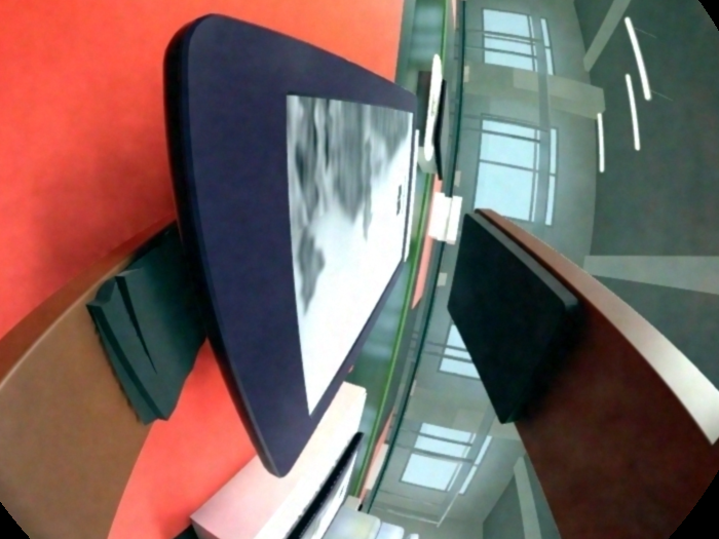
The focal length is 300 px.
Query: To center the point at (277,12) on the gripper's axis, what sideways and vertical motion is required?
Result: Approximately 2.5 cm left and 8.0 cm up.
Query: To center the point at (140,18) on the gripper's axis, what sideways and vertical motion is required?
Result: Approximately 5.0 cm left and 6.5 cm up.
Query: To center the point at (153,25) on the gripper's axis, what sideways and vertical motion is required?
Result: Approximately 4.8 cm left and 6.3 cm up.
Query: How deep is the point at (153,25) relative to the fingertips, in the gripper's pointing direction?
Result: Roughly 1.5 cm.
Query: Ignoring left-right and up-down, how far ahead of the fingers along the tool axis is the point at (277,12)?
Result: 6.9 cm along the approach axis.
